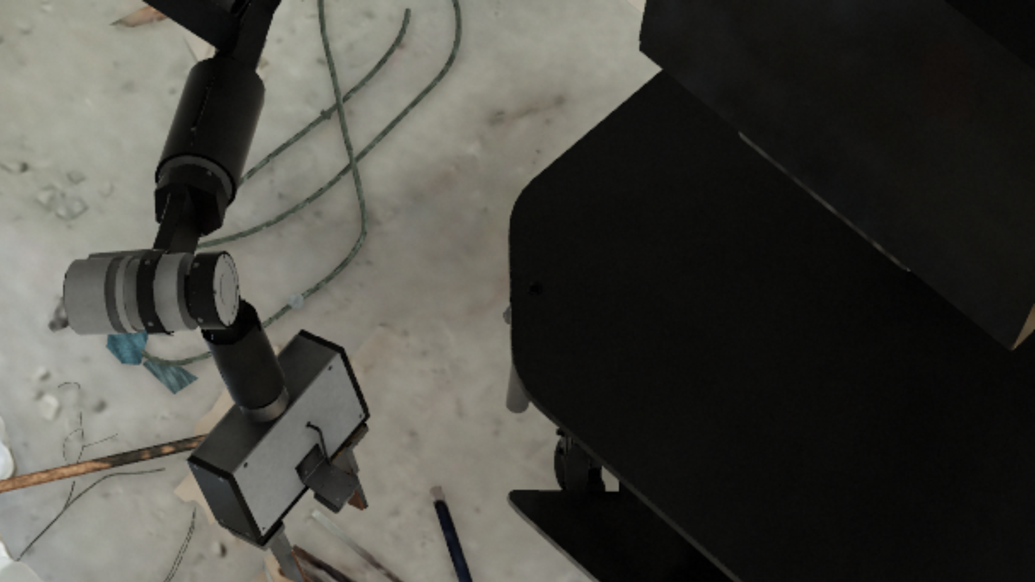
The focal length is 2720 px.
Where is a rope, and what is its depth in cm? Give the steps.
Pixel: (162, 367)
Edges: (105, 345), (190, 372)
Span in the image = sqrt((190 - 105)^2 + (372 - 345)^2) = 89 px
Physical span ≈ 8.0 cm
Depth = focal length * physical span / span in the image = 2720 * 8.0 / 89 = 244.5 cm
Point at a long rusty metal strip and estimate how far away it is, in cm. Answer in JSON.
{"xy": [144, 454], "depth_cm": 236.6}
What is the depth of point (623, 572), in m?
2.22
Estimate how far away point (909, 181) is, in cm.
170.8
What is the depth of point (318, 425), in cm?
206.7
